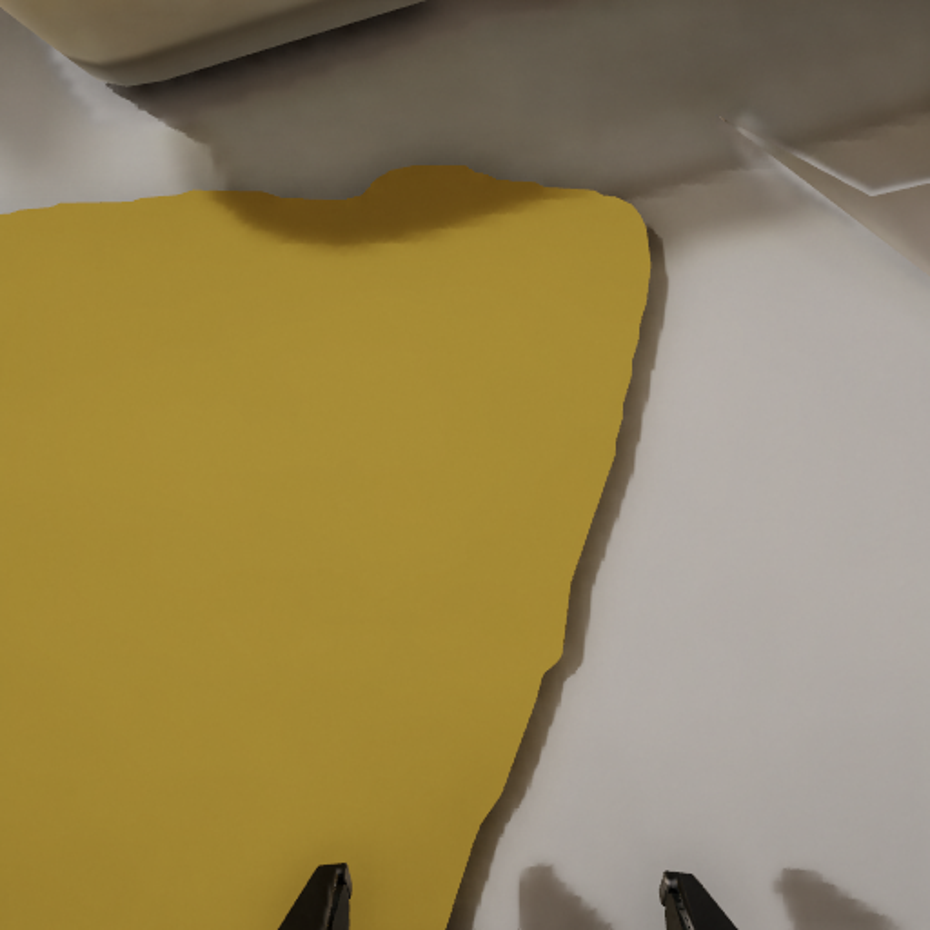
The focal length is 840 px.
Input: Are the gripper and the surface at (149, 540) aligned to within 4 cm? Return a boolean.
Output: false
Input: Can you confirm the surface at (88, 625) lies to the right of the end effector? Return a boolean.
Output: false
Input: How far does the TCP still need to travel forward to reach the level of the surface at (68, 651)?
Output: about 4.5 cm
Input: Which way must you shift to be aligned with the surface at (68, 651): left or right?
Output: left
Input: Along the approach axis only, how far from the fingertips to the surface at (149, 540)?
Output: about 5.7 cm
